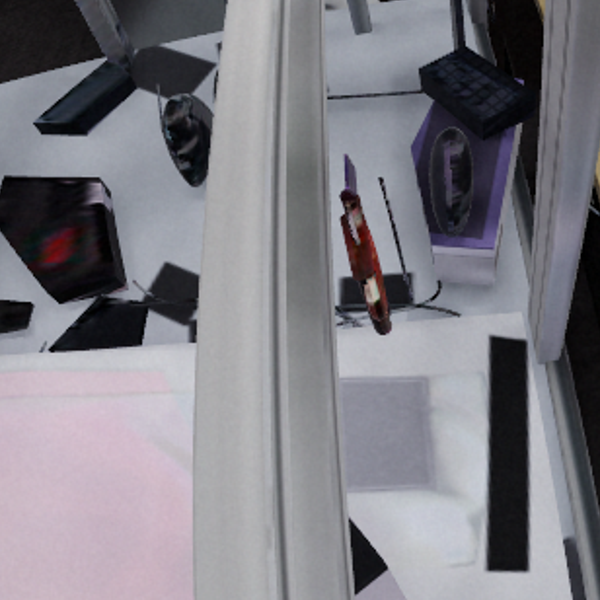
Input: Order the spot at pixel (337, 583) and the spot at pixel (299, 318) by distance to the camera: which is closest?
(A) the spot at pixel (337, 583)
(B) the spot at pixel (299, 318)
Output: A
Input: In this picture, how far from the camera is the black box at (454, 86)?
(A) 22cm
(B) 90cm
(C) 44cm
Output: B
Input: Is the spot at pixel (450, 250) further away from the camera than the spot at pixel (314, 591)?
(A) No
(B) Yes
Output: B
Input: Depth estimate for the spot at pixel (186, 149), please.
(A) 102cm
(B) 33cm
(C) 58cm
(D) 179cm
Output: A
